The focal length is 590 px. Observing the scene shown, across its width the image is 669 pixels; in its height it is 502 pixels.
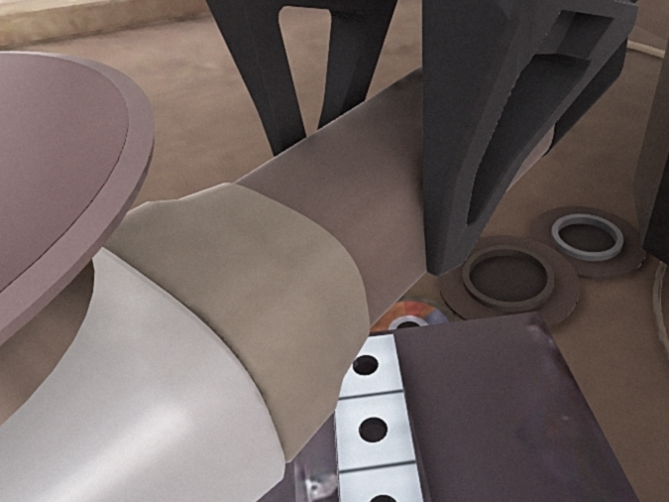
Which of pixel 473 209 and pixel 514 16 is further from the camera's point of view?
pixel 473 209

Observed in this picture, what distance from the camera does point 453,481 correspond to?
0.228 metres

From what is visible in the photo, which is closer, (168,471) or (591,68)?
(168,471)

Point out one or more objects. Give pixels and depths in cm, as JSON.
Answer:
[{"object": "flanged ring", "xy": [574, 227], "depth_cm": 49.7}, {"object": "flat metal strip", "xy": [365, 399], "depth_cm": 24.9}]

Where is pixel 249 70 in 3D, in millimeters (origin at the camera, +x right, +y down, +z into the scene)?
(-22, -48, 156)

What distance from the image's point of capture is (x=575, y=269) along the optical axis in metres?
0.453

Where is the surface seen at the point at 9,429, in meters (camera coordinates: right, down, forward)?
(-0.048, 0.026, 0.094)

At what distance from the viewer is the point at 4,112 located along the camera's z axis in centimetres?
8.5

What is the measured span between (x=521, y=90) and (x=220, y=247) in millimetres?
85

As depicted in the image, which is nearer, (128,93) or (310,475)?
(128,93)

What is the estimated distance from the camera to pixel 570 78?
0.451 ft

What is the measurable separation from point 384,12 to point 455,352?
16.1 centimetres

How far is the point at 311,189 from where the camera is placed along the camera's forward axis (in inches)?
5.49

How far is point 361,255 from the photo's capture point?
0.427 feet

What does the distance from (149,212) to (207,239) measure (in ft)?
0.064

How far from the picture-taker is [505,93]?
11.2 cm

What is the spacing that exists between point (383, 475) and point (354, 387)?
0.137ft

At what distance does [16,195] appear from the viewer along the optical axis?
6.7 centimetres
